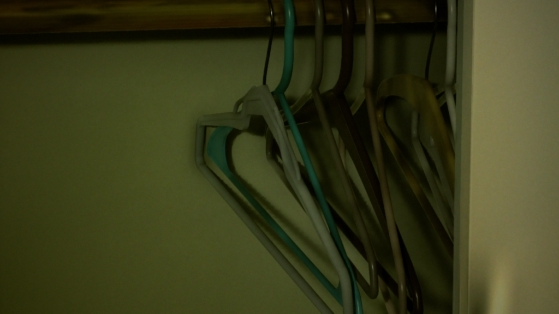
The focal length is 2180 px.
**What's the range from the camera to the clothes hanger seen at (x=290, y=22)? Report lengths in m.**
1.85m

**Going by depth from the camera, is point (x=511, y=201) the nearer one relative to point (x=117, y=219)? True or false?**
True

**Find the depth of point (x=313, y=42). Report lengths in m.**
2.12m

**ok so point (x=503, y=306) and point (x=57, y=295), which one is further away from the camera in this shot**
Point (x=57, y=295)

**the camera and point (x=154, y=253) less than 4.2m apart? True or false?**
True

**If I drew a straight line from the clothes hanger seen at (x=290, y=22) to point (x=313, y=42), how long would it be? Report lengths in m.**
0.27m

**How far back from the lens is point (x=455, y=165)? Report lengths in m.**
1.35m

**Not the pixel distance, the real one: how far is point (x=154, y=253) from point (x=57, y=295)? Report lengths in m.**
0.11m

